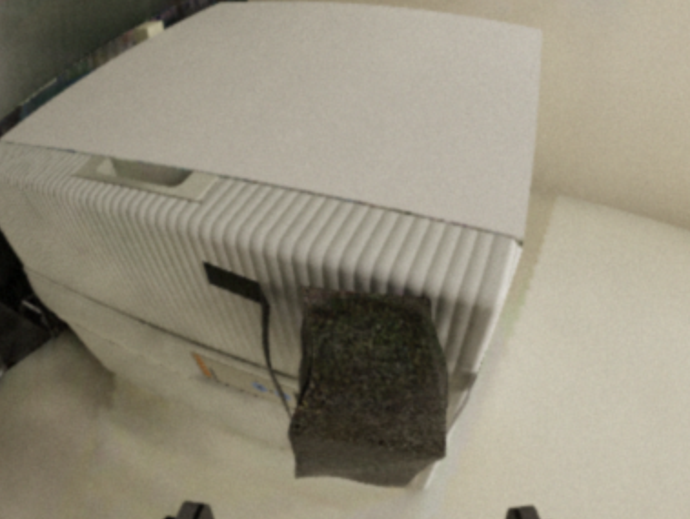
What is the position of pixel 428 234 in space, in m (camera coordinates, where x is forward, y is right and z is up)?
(0.204, 0.039, 0.012)

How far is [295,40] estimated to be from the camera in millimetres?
390

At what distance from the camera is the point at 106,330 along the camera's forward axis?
14.61 inches

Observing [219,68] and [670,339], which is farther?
[670,339]

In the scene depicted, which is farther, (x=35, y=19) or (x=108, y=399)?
(x=108, y=399)

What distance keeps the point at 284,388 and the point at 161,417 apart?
0.914 feet

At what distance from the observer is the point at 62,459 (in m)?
0.431

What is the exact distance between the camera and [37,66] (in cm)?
36.1

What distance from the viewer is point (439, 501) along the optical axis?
1.400 feet

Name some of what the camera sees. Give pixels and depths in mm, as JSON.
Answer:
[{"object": "white boxy appliance", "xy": [266, 148], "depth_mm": 259}, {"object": "dark grey foam block", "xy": [348, 423], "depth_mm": 155}]

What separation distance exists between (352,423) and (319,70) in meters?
0.280

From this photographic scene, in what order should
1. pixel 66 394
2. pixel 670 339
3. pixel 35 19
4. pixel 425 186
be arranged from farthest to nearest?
pixel 670 339 → pixel 66 394 → pixel 35 19 → pixel 425 186

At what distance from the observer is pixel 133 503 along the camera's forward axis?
40.3 cm

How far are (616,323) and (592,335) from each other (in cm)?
7.1

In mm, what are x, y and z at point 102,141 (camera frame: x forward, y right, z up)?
(283, -179, 86)

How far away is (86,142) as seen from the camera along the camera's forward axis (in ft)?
0.934

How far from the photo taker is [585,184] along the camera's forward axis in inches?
39.71

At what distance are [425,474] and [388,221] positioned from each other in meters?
0.276
